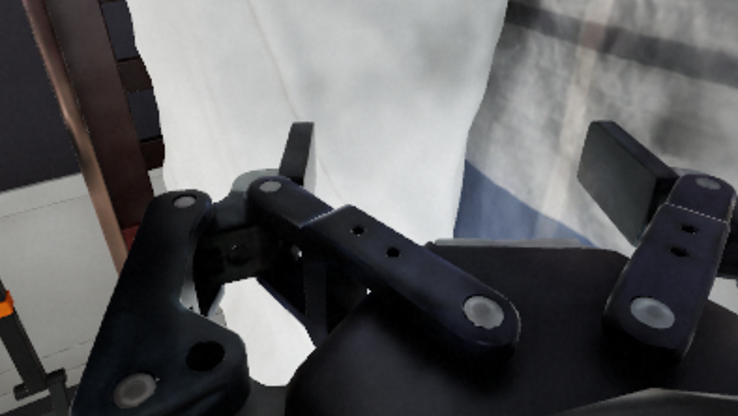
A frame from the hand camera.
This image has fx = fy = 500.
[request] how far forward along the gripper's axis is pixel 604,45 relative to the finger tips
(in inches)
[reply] 0.9 inches
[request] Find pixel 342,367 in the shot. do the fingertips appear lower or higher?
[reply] higher
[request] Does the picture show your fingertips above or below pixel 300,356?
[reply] above
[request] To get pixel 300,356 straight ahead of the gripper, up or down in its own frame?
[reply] down
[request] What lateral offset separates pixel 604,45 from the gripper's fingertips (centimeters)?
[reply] right by 6.2 centimeters
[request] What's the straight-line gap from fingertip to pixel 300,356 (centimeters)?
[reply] 24.6 centimeters
